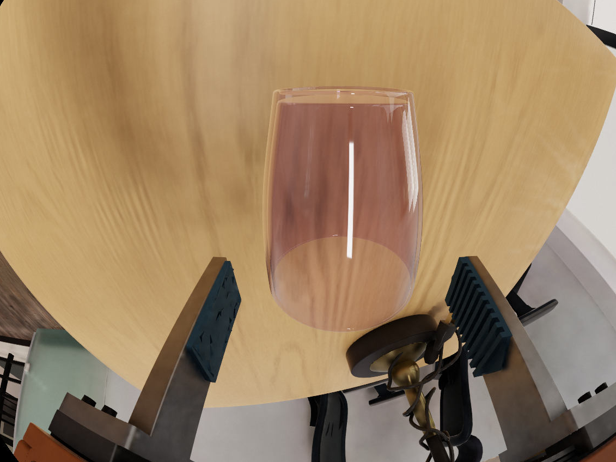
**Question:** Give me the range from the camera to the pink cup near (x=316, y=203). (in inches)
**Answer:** Approximately 3 inches.

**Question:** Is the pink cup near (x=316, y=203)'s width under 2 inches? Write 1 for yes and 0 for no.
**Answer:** 0

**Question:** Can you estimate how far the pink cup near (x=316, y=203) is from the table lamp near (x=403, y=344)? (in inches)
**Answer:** Approximately 10 inches.

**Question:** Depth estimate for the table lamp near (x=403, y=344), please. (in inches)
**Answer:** Approximately 11 inches.

